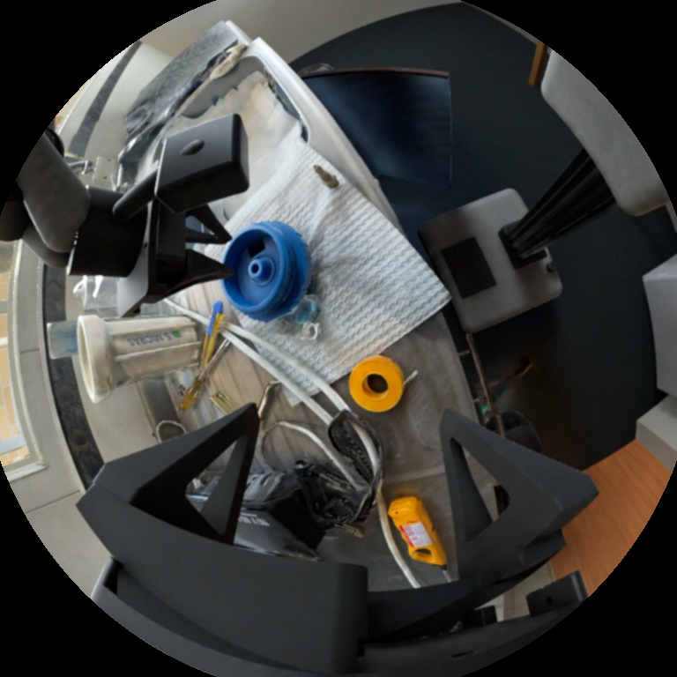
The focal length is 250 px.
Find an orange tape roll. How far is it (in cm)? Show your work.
Pixel: (375, 405)
Endpoints: (361, 406), (393, 360)
Size in the image = sqrt((393 - 361)^2 + (406 - 360)^2) = 56 px
Physical size ≈ 5.4 cm
Distance from the camera = focal length * physical size / size in the image = 250 * 5.4 / 56 = 24.1 cm
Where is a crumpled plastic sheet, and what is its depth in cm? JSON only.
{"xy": [151, 130], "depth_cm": 35.9}
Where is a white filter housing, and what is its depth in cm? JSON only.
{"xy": [105, 361], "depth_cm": 19.2}
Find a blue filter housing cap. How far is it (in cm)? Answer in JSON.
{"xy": [263, 271], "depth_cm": 23.4}
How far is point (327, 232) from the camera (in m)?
0.240
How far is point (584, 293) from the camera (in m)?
0.743
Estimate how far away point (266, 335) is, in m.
0.289
